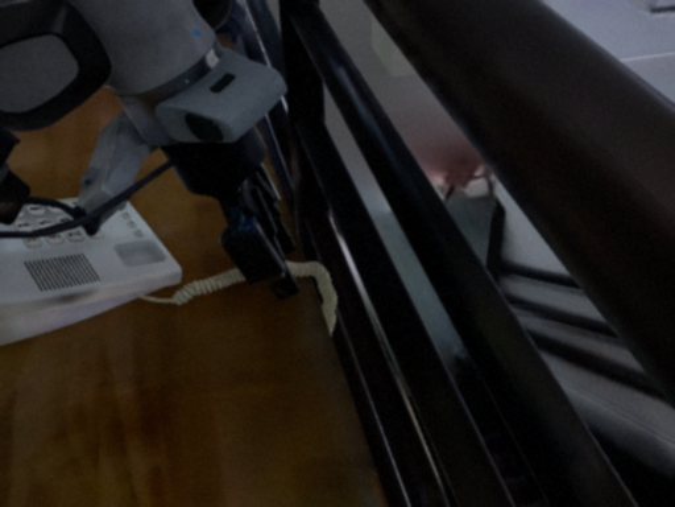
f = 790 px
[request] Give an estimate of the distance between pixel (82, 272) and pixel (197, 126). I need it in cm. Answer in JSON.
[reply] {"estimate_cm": 19.6}
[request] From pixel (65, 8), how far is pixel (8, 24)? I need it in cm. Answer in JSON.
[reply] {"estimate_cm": 3.8}
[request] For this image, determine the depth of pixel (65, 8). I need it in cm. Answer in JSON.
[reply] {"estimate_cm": 52.0}
